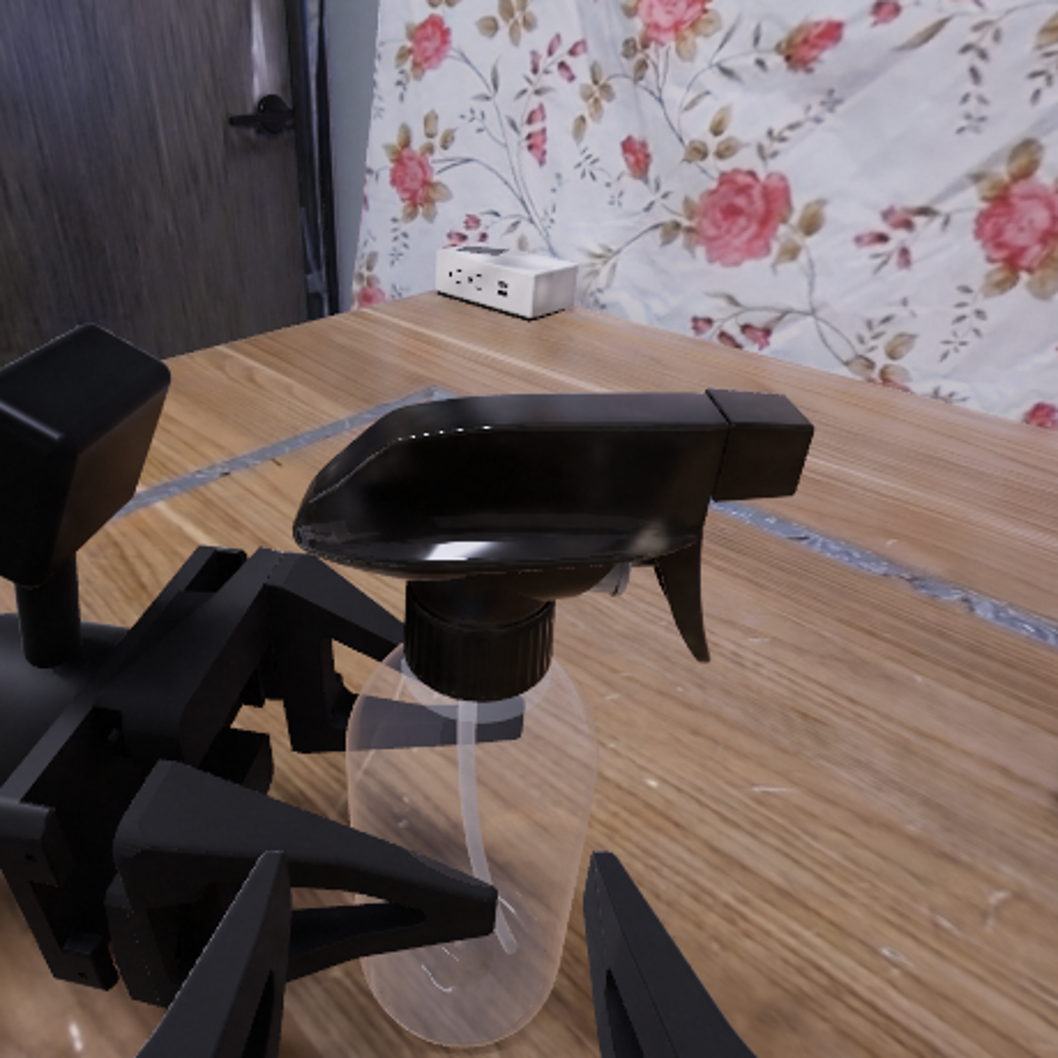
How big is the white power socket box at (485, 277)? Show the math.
Actual size ≈ 15.4 cm
Endpoints: (436, 266), (573, 297)
Apparent size = √((573 − 436)² + (297 − 266)²) = 140 px
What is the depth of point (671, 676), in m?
0.343
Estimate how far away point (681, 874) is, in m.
0.261
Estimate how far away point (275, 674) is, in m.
0.231
